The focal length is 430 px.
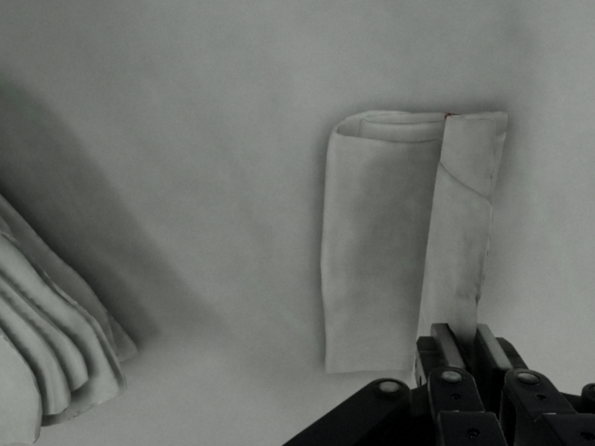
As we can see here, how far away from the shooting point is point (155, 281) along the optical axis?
0.22 m

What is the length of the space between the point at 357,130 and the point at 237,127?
0.05m

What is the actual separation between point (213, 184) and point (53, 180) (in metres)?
0.06

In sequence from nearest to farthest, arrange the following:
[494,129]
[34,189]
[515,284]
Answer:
[494,129], [34,189], [515,284]

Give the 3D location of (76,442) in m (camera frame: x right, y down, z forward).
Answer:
(-0.126, 0.128, 0.258)

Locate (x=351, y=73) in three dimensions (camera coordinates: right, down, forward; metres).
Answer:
(0.024, -0.063, 0.187)

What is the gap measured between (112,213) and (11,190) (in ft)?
0.13

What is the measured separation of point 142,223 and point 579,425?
0.605ft

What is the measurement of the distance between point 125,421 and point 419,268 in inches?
7.46

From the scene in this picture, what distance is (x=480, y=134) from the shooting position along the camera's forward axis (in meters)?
0.15

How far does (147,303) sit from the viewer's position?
224 millimetres

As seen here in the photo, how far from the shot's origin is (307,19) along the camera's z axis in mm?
178

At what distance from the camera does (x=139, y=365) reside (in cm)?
23.9

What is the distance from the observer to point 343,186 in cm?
19.7

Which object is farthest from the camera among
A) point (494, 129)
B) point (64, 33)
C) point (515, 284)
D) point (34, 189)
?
point (515, 284)

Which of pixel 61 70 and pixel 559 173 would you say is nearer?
pixel 61 70

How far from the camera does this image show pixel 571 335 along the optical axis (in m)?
0.26

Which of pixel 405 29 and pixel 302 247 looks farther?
pixel 302 247

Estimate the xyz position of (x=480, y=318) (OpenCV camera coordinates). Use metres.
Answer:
(0.111, 0.057, 0.246)

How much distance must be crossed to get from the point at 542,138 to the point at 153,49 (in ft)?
0.58

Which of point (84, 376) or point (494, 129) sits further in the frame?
point (84, 376)

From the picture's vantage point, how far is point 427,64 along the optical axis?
18.7cm

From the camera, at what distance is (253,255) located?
0.714 feet
